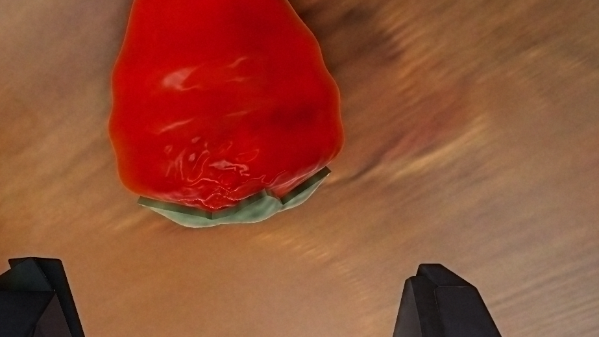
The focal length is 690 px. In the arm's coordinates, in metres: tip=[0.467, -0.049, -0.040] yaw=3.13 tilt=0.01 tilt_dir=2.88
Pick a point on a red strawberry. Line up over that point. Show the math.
Red strawberry: at (225, 145)
Where the gripper would land: (237, 202)
Gap right in the picture ≈ -0.001 m
Gap up in the picture ≈ 0.025 m
Picture right, in the arm's axes = (cos(yaw), sin(yaw)) = (cos(3.13), sin(3.13)) = (-1.000, 0.012)
Picture up, in the arm's axes = (-sin(yaw), cos(yaw)) = (-0.012, -1.000)
Move = gap right × picture right + gap up × picture up = -0.001 × (-1.000, 0.012) + 0.025 × (-0.012, -1.000) = (0.001, -0.025) m
New position = tip + move = (0.467, -0.049) + (0.001, -0.025) = (0.468, -0.074) m
Distance to move = √(0.001² + (-0.025)²) = 0.025 m
Lined up already (within 0.02 m)? 0.025 ≥ 0.02, so no
